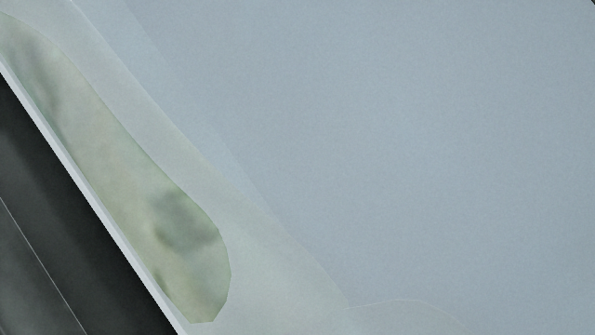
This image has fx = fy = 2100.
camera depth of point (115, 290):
0.71 metres
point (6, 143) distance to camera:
0.72 metres
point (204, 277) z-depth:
0.67 metres
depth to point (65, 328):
0.68 metres
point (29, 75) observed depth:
0.70 metres
